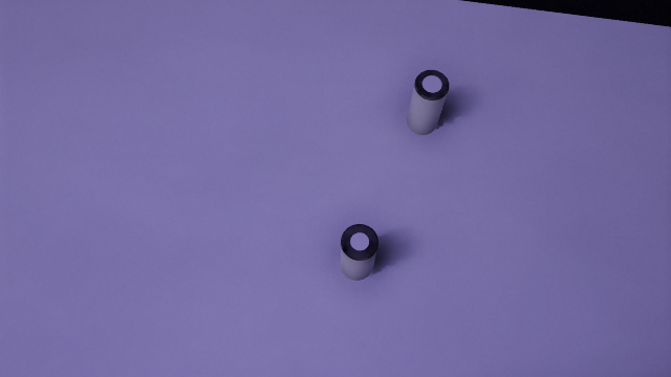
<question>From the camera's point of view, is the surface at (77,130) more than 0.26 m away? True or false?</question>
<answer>false</answer>
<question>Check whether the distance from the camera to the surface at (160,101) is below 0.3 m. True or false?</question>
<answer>true</answer>
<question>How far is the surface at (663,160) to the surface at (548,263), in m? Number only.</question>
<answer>0.040</answer>
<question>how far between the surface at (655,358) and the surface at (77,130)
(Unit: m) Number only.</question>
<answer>0.145</answer>
